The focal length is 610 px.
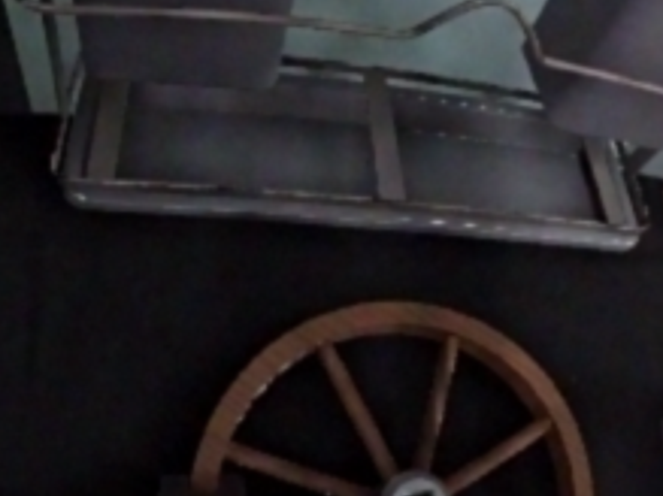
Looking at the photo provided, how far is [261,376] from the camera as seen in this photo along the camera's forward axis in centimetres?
18.1

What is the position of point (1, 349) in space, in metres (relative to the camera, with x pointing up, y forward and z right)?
(-0.033, 0.178, -0.107)

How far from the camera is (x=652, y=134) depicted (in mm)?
200

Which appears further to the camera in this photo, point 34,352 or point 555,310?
point 555,310

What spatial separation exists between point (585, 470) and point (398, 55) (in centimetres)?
49.3

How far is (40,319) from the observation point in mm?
186

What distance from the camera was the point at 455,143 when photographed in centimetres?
25.9

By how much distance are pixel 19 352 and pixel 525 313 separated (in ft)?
0.607

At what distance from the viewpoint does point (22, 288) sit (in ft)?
0.619

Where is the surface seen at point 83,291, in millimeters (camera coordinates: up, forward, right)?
(-15, 194, -83)

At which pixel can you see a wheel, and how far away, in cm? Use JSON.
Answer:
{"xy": [398, 316], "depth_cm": 20.1}

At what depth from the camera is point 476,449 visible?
20.1 cm

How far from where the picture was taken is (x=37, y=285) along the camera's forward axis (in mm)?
191

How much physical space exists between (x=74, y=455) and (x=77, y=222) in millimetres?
84

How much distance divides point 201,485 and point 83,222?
0.103 metres

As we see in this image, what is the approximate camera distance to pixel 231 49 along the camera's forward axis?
15.9 cm
